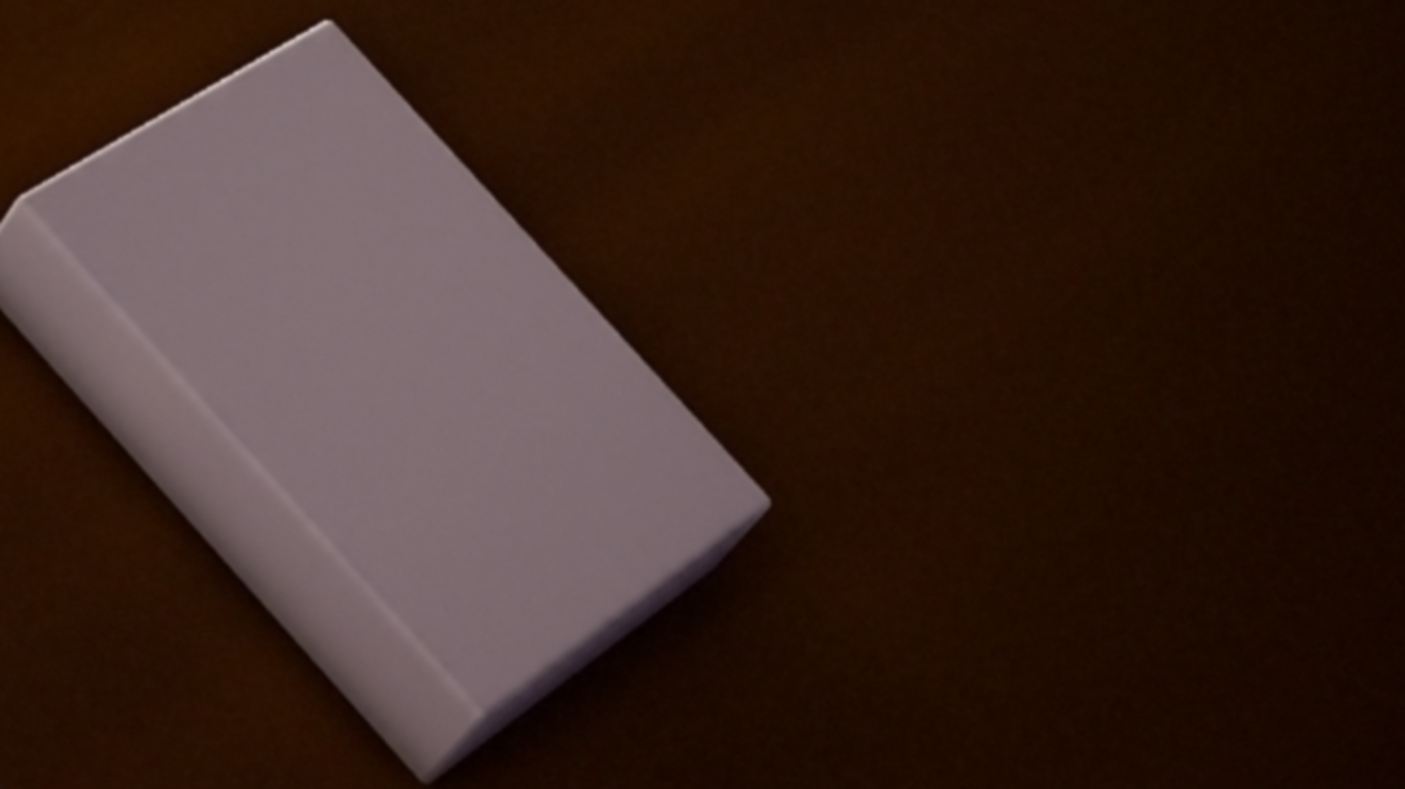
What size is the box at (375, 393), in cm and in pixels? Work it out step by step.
Real size ≈ 9.2 cm
Edge pixels: (139, 128), (604, 650)
Size in pixels = sqrt((604 - 139)^2 + (650 - 128)^2) = 699 px
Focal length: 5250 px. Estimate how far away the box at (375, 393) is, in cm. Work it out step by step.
Distance from the camera = focal length * real size / size in pixels = 5250 * 9.2 / 699 = 69.1 cm
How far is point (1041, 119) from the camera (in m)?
0.800
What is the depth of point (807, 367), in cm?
74.5
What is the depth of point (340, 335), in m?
0.683
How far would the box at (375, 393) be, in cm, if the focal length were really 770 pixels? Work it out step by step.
Distance from the camera = focal length * real size / size in pixels = 770 * 9.2 / 699 = 10.1 cm
